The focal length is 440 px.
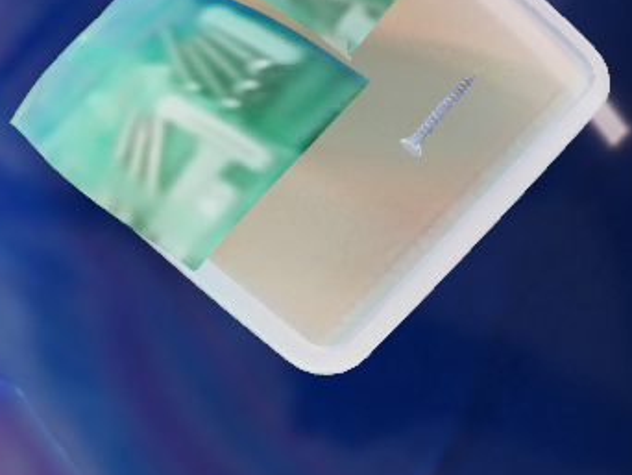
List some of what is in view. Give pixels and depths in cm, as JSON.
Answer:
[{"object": "silver screw", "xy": [414, 145], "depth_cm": 10.5}]

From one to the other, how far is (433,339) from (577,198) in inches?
2.29

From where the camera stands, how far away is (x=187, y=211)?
93mm

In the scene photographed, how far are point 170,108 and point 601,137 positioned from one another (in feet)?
0.386

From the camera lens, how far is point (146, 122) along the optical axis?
0.324 feet

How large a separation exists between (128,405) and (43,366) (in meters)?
0.037

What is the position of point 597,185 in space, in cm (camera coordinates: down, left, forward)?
(-1.8, -8.0, 10.9)

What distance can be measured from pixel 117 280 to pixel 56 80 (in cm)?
6.5

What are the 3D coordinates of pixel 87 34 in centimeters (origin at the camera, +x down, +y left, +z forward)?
(-6.6, 7.1, 11.6)

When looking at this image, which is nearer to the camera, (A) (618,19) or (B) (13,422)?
(A) (618,19)

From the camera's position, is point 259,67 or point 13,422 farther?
point 13,422

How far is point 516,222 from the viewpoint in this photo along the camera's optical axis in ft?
0.365

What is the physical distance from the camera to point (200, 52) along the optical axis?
0.343 feet

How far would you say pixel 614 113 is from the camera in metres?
0.108

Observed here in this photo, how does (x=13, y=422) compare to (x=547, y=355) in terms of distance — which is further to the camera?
(x=13, y=422)

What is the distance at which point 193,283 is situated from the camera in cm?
12.1

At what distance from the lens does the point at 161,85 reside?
0.103 m

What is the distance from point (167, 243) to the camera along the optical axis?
3.62 inches
